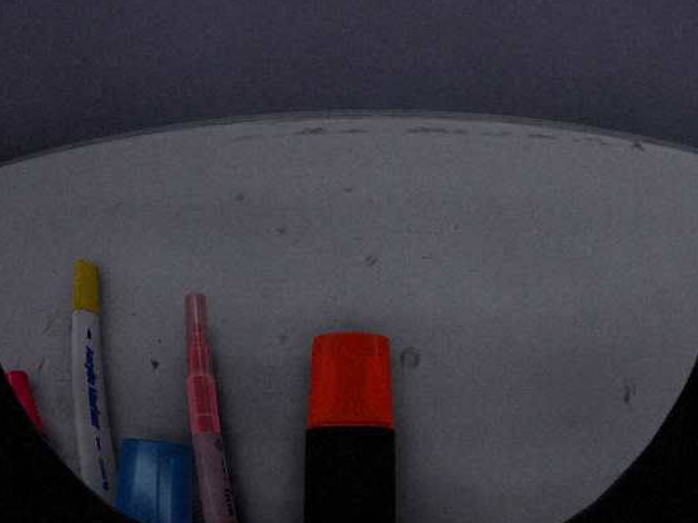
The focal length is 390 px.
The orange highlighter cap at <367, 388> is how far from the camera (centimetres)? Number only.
11.2

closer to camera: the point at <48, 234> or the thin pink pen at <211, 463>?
thin pink pen at <211, 463>

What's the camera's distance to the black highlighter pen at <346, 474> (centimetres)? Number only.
9.7

